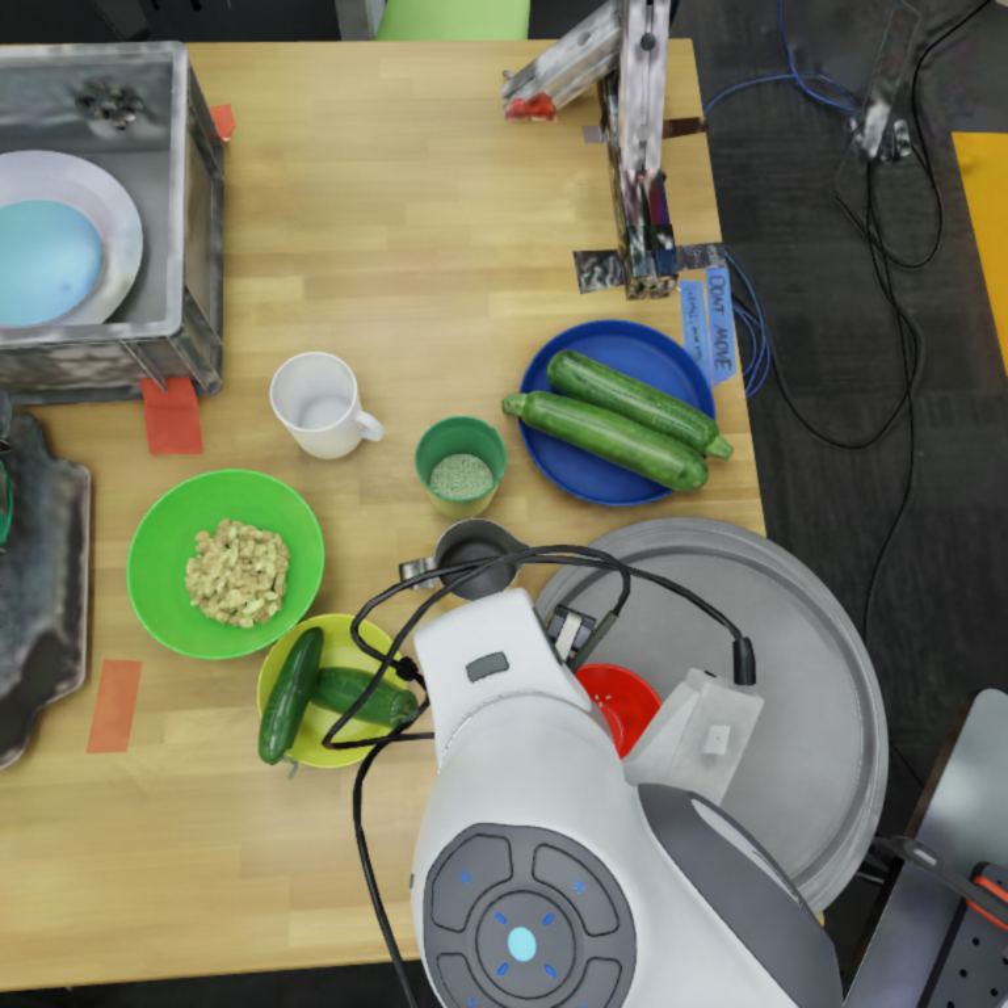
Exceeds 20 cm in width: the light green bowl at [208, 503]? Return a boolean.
False
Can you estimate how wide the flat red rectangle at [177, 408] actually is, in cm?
4.9
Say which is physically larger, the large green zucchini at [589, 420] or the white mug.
large green zucchini
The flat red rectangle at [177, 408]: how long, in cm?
7.0
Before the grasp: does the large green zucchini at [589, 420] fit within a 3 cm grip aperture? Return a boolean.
False
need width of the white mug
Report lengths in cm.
6.7
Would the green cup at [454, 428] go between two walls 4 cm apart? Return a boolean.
False
